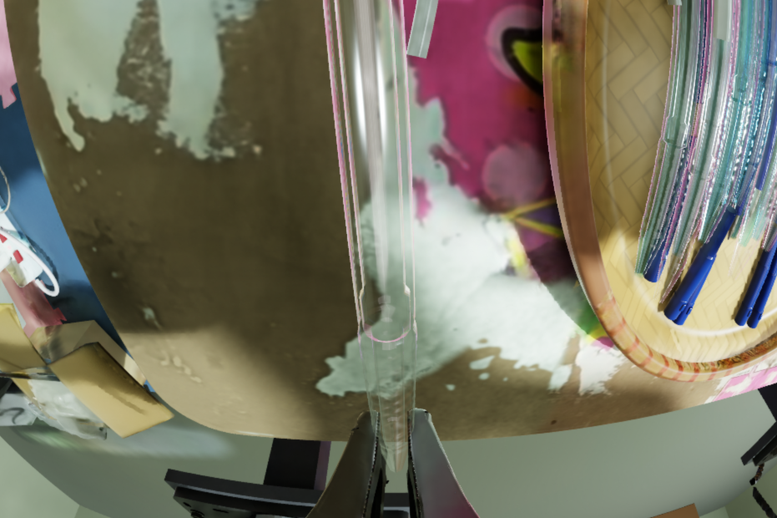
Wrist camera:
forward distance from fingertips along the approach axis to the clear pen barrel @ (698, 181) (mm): 30
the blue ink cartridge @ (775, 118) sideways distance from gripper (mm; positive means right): 118
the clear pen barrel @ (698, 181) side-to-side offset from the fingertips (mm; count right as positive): 92
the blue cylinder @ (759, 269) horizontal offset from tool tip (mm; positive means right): 172
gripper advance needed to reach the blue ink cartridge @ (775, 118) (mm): 24
